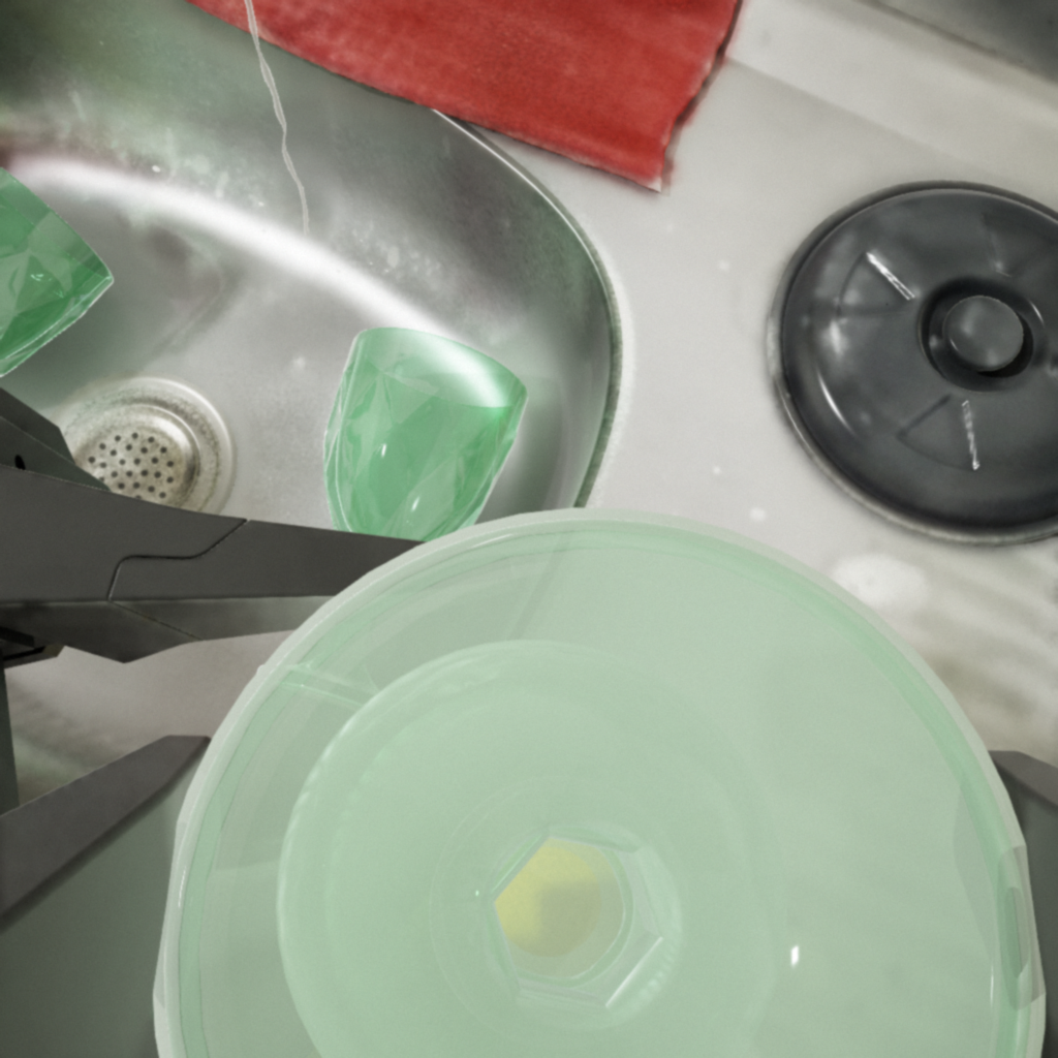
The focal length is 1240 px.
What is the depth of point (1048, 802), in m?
0.091
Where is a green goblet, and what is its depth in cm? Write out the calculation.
Position in the image: (381, 455)
Opposite edges: (329, 415), (503, 468)
Size in the image = √((503 - 329)² + (468 - 415)²) = 182 px
True size ≈ 7.7 cm
Distance from the camera = focal length × true size / size in the image = 1240 × 7.7 / 182 = 52.5 cm
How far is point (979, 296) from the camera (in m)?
0.451
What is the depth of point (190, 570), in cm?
16.1
